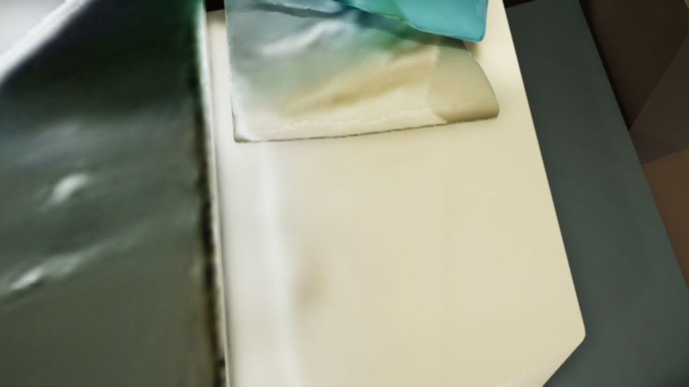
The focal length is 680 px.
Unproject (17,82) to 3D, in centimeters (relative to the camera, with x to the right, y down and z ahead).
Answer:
(-6.5, -2.2, 13.4)

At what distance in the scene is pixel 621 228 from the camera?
0.532ft

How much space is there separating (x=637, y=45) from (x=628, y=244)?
0.183 feet

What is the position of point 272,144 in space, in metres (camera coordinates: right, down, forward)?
(-0.015, -0.010, 0.138)

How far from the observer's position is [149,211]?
0.12 meters

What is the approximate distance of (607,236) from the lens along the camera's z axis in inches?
6.32

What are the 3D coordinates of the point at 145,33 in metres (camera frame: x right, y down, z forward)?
(-0.042, -0.034, 0.143)

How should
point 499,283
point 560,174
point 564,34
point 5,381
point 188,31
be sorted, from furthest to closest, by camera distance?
point 564,34 > point 560,174 > point 188,31 > point 499,283 > point 5,381

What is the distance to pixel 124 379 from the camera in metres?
0.10

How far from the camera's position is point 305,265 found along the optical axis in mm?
123

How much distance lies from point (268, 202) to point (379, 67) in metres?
0.04

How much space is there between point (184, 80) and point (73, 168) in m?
0.03

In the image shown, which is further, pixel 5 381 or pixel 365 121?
pixel 365 121

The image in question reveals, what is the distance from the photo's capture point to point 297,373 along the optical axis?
112mm

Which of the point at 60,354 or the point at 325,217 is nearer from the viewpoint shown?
the point at 60,354

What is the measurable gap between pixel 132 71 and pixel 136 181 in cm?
2.8

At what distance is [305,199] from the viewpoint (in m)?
0.13

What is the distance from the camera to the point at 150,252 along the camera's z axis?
114 mm

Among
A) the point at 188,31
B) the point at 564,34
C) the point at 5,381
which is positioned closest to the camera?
the point at 5,381

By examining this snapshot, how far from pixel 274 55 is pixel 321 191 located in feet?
0.11

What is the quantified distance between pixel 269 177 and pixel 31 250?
0.146ft

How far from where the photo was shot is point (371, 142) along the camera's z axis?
139 mm

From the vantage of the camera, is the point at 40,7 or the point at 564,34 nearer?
the point at 40,7
